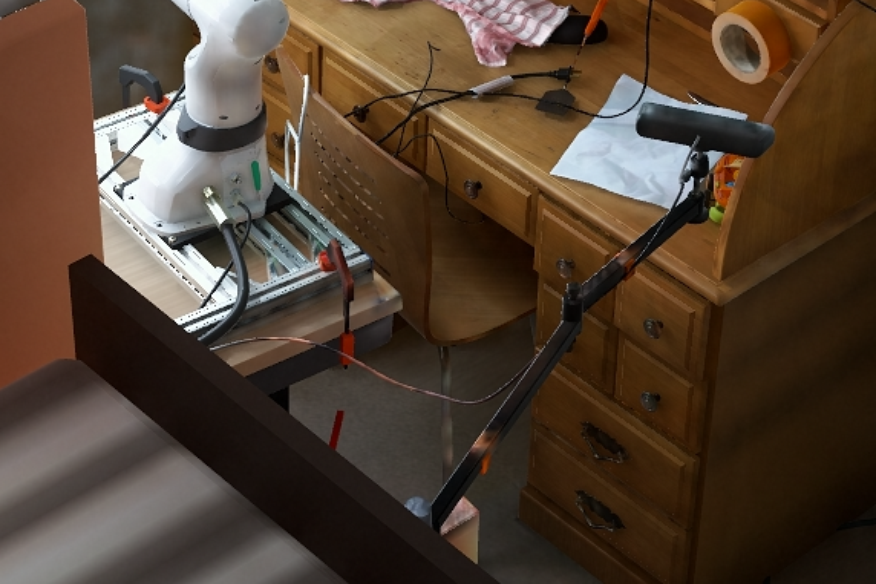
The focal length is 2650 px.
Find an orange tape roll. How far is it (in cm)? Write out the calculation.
Pixel: (760, 16)
Edges: (731, 7), (771, 74)
Size in pixels = √((771 - 731)² + (74 - 7)²) = 78 px
Real size ≈ 11.7 cm
Depth = focal length · real size / size in pixels = 2650 · 11.7 / 78 = 397.5 cm
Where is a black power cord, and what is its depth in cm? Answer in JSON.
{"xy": [489, 88], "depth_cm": 415.5}
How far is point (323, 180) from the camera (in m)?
4.240
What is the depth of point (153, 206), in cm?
381.6
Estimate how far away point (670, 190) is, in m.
3.960
